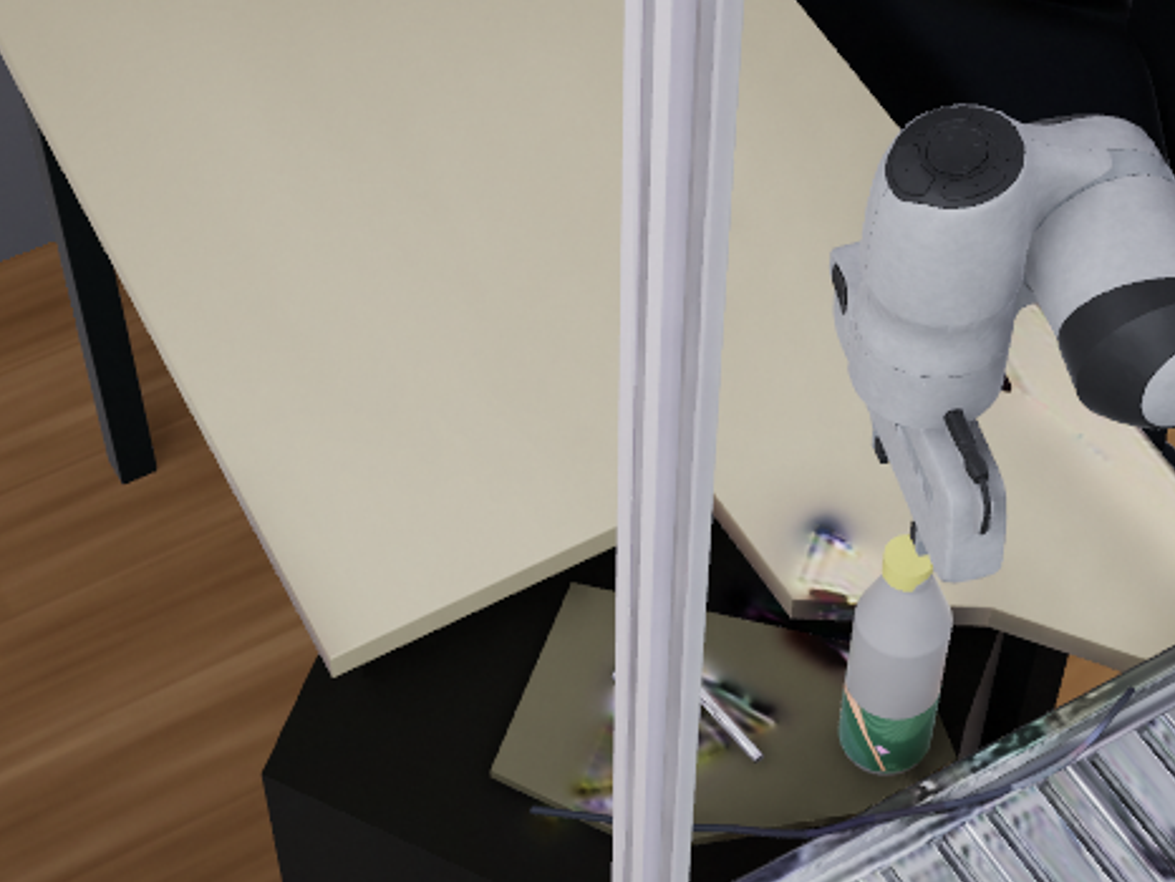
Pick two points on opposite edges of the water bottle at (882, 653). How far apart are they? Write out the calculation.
Actual size ≈ 6.2 cm
Edges: (849, 647), (945, 664)
Apparent size = √((945 − 849)² + (664 − 647)²) = 97 px
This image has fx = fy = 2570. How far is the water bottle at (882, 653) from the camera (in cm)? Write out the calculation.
Depth = focal length × actual size ÷ apparent size = 2570 × 6.2 ÷ 97 = 164.3 cm
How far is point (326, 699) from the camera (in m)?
1.763
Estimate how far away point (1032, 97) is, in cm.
242.8
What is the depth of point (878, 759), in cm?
170.7
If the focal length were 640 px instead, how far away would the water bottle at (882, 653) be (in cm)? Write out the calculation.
Depth = focal length × actual size ÷ apparent size = 640 × 6.2 ÷ 97 = 40.9 cm
